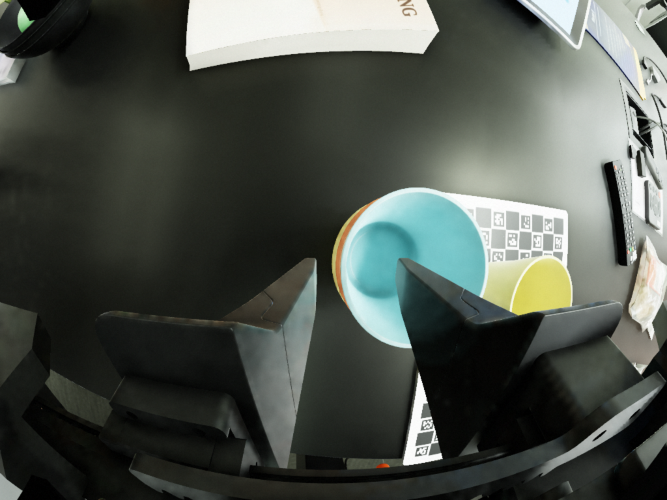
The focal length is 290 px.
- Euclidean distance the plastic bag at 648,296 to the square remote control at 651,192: 19.8 centimetres
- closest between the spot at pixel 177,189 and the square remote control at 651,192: The spot at pixel 177,189
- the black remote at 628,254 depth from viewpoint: 27.4 centimetres
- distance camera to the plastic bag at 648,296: 27.1 centimetres
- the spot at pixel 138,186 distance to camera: 22.7 centimetres
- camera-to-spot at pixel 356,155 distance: 24.7 centimetres
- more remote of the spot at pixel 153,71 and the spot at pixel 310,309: The spot at pixel 153,71
